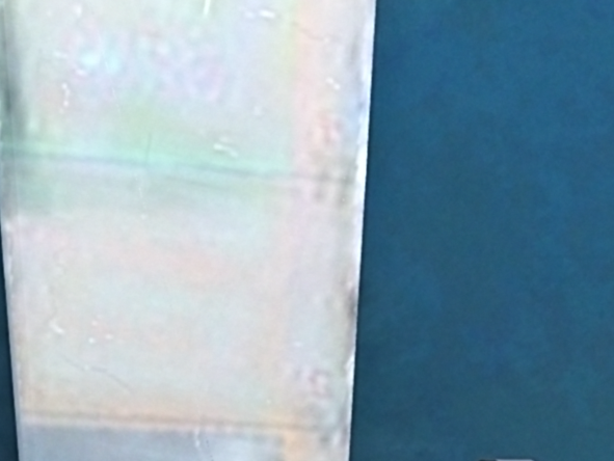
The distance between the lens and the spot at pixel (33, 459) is 164 millimeters.
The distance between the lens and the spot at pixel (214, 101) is 157 millimeters.
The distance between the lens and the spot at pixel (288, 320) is 166 millimeters.
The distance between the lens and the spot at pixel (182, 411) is 167 millimeters.
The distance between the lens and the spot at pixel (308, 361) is 168 millimeters.
